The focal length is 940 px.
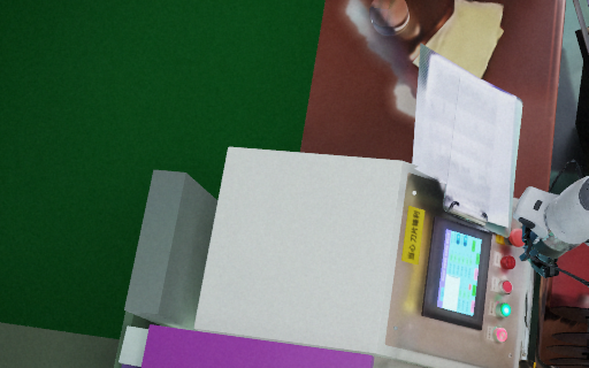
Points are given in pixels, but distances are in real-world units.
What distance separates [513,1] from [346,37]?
0.45m

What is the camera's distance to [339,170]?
1.88 m

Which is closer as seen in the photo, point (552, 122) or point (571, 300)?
point (552, 122)

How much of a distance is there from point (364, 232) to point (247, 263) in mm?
241

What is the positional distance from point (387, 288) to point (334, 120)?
0.80 m

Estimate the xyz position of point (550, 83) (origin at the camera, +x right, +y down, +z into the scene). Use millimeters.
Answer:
(651, -256, 2378)

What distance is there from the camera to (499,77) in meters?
2.42

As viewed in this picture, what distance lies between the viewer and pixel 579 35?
2.46 meters

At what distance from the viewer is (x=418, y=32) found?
2508 mm

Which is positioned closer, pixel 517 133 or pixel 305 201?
pixel 305 201

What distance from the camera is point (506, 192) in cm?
195.0

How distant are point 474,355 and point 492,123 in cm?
49.0

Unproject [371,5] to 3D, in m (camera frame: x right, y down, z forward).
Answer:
(0.205, -0.479, 2.504)

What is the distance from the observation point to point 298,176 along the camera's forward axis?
1.90m

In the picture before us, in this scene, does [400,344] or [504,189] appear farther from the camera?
[504,189]

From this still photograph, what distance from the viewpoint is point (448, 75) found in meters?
1.97

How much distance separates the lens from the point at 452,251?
1863 mm
